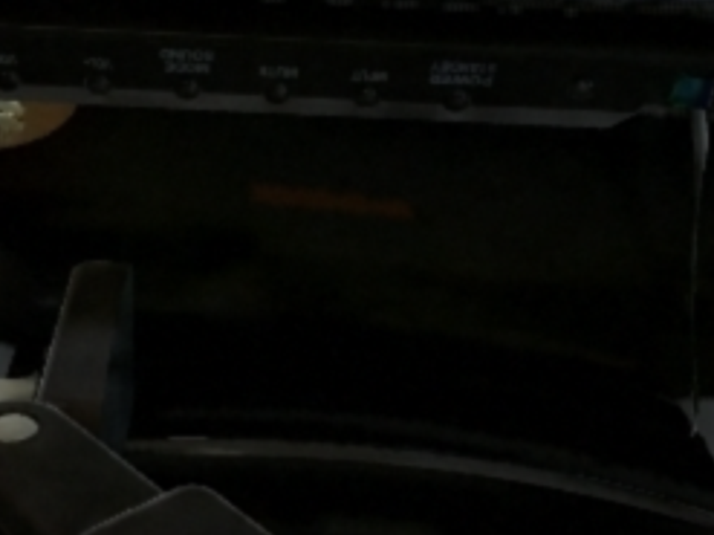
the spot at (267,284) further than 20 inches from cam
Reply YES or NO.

NO.

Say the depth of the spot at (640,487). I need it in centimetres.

The spot at (640,487) sits about 29.3 centimetres away.

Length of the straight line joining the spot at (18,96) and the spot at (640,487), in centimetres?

Close to 17.9 centimetres.

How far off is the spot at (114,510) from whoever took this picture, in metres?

Maybe 0.101 metres.

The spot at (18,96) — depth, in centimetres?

The depth is 18.2 centimetres.

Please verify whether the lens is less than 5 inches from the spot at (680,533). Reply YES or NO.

NO.

